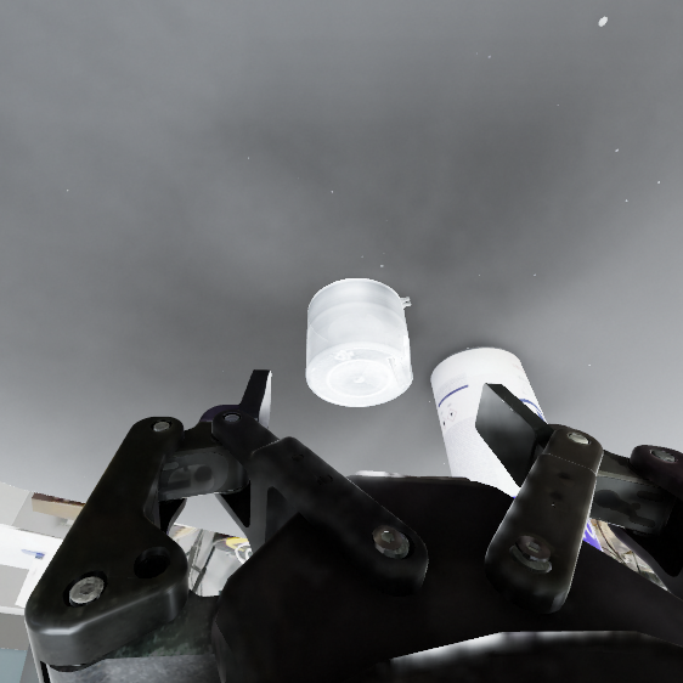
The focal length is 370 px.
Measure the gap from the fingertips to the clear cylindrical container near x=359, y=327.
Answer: Estimated at 34 mm.
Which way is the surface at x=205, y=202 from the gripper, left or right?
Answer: Left, no doubt.
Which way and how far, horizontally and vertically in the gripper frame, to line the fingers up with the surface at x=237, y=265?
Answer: It's 68 mm to the left and 44 mm up in the gripper's frame.
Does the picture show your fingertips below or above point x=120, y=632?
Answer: In the picture, the fingertips are above point x=120, y=632.
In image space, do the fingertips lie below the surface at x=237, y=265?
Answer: Yes.
